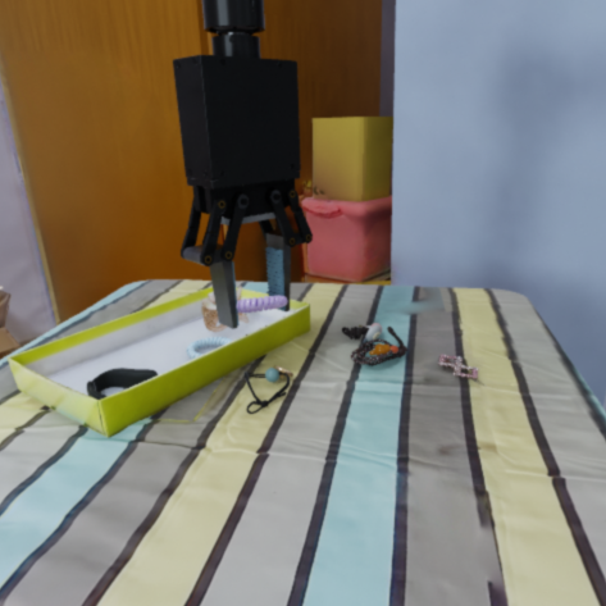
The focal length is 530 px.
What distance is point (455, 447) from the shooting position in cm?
39.6

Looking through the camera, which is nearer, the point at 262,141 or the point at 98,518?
the point at 98,518

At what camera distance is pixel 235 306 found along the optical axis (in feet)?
1.538

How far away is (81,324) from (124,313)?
0.059 m

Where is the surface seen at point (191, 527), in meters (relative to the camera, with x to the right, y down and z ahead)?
(-0.071, 0.143, 0.328)

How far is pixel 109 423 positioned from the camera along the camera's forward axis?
42.6cm

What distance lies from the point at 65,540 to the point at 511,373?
0.410 metres

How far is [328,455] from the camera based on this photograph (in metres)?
0.392

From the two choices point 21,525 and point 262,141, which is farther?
point 262,141

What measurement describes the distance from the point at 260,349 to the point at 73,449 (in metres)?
0.213

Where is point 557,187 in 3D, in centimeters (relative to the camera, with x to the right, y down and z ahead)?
(49.9, -22.4, 103.4)

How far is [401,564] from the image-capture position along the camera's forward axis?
0.956 ft

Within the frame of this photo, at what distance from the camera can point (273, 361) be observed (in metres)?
0.560

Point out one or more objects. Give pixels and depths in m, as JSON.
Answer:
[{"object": "dark brown bead bracelet", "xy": [383, 349], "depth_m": 0.531}, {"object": "yellow box", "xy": [365, 154], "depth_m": 1.283}, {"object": "black cord hair tie", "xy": [276, 372], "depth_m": 0.506}]

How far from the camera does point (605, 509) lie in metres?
0.329

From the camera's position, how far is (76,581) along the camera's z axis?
0.289 m

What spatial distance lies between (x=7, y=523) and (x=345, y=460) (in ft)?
0.755
